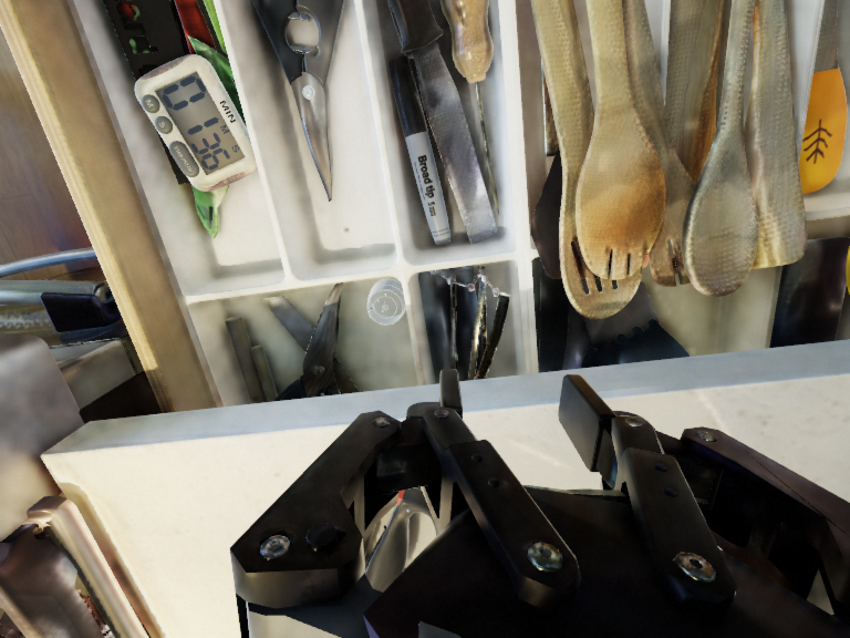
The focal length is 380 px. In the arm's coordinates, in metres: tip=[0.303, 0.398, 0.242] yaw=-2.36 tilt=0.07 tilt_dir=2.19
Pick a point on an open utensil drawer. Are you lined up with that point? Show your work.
Open utensil drawer: at (73, 89)
Where the gripper would land: (473, 285)
Error right in the picture ≈ -0.275 m
Error up in the picture ≈ 0.133 m
Picture right, in the arm's axes = (cos(yaw), sin(yaw)) = (cos(-2.36), sin(-2.36)) = (-0.710, -0.704)
Picture up, in the arm's axes = (-sin(yaw), cos(yaw)) = (0.704, -0.710)
Move = error right * picture right + error up * picture up = -0.275 * (-0.710, -0.704) + 0.133 * (0.704, -0.710) = (0.289, 0.099) m
Target = tip + move = (0.303, 0.398) + (0.289, 0.099) = (0.592, 0.497) m
Distance to move = sqrt(0.289^2 + 0.099^2) = 0.305 m
Lined up (within 0.02 m)? 0.305 >= 0.02, so no
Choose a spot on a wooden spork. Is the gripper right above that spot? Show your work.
Wooden spork: at (619, 223)
Where the gripper would land: (473, 285)
Error right in the picture ≈ 0.088 m
Error up in the picture ≈ 0.063 m
Picture right, in the arm's axes = (cos(yaw), sin(yaw)) = (cos(-2.36), sin(-2.36)) = (-0.710, -0.704)
Picture up, in the arm's axes = (-sin(yaw), cos(yaw)) = (0.704, -0.710)
Move = error right * picture right + error up * picture up = 0.088 * (-0.710, -0.704) + 0.063 * (0.704, -0.710) = (-0.018, -0.107) m
Target = tip + move = (0.303, 0.398) + (-0.018, -0.107) = (0.285, 0.291) m
Distance to move = sqrt((-0.018)^2 + (-0.107)^2) = 0.109 m
Lined up (within 0.02 m)? 0.109 >= 0.02, so no
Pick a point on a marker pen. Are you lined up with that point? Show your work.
Marker pen: at (439, 229)
Where the gripper would land: (473, 285)
Error right in the picture ≈ -0.032 m
Error up in the picture ≈ 0.049 m
Picture right, in the arm's axes = (cos(yaw), sin(yaw)) = (cos(-2.36), sin(-2.36)) = (-0.710, -0.704)
Picture up, in the arm's axes = (-sin(yaw), cos(yaw)) = (0.704, -0.710)
Move = error right * picture right + error up * picture up = -0.032 * (-0.710, -0.704) + 0.049 * (0.704, -0.710) = (0.057, -0.012) m
Target = tip + move = (0.303, 0.398) + (0.057, -0.012) = (0.360, 0.386) m
Distance to move = sqrt(0.057^2 + (-0.012)^2) = 0.058 m
Lined up (within 0.02 m)? 0.058 >= 0.02, so no
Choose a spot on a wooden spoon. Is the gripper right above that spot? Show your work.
Wooden spoon: at (718, 244)
Where the gripper would land: (473, 285)
Error right in the picture ≈ 0.165 m
Error up in the picture ≈ 0.051 m
Picture right, in the arm's axes = (cos(yaw), sin(yaw)) = (cos(-2.36), sin(-2.36)) = (-0.710, -0.704)
Picture up, in the arm's axes = (-sin(yaw), cos(yaw)) = (0.704, -0.710)
Move = error right * picture right + error up * picture up = 0.165 * (-0.710, -0.704) + 0.051 * (0.704, -0.710) = (-0.081, -0.152) m
Target = tip + move = (0.303, 0.398) + (-0.081, -0.152) = (0.222, 0.246) m
Distance to move = sqrt((-0.081)^2 + (-0.152)^2) = 0.172 m
Lined up (within 0.02 m)? 0.172 >= 0.02, so no
